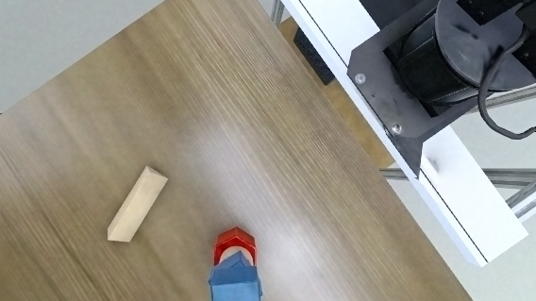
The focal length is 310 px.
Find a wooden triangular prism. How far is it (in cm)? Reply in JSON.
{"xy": [140, 192], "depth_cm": 29.9}
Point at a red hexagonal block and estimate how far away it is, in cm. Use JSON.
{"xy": [230, 238], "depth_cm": 27.7}
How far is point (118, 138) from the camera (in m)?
0.32
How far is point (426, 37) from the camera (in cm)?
27.2
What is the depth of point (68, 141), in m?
0.32
